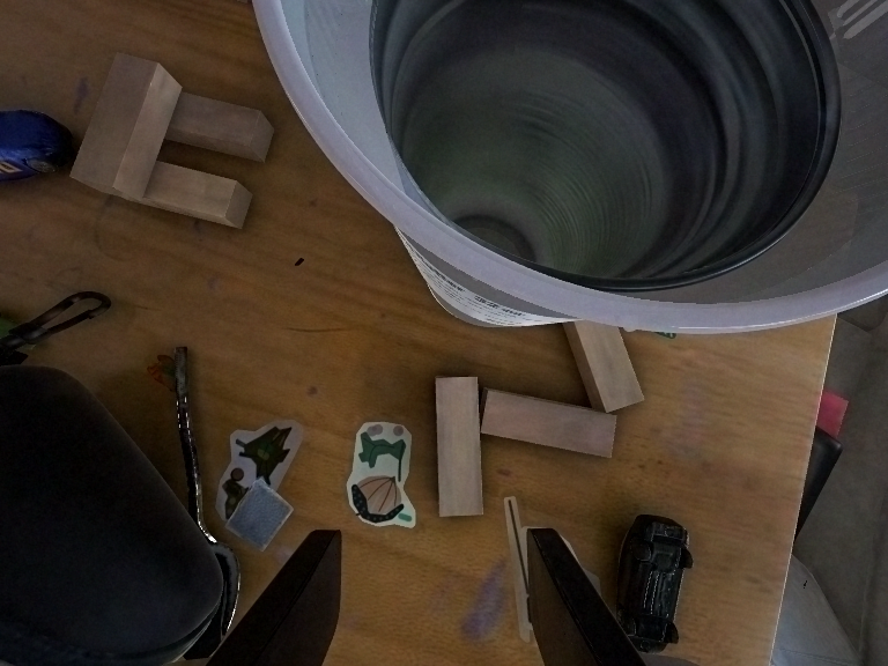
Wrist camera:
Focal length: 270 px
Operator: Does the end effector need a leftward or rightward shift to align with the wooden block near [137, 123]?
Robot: left
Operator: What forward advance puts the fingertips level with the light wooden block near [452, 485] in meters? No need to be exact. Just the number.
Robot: 0.09
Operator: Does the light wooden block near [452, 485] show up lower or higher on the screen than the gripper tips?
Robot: higher
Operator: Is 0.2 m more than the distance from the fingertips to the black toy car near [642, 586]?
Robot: yep
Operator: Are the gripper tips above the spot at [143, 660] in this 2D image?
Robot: yep
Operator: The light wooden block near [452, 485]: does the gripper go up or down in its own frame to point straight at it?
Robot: down
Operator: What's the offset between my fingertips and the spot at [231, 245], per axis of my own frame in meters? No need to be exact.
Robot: 0.13 left, then 0.12 up, then 0.10 forward
